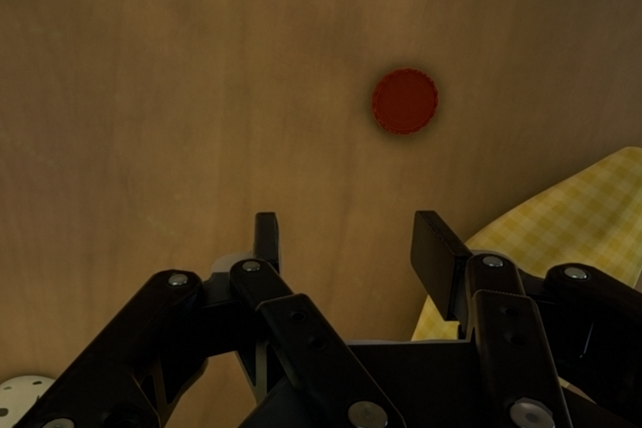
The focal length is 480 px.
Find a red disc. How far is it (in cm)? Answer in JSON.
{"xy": [407, 100], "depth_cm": 22.9}
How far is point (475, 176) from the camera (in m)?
0.249
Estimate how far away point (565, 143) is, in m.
0.245
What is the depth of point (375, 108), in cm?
22.8
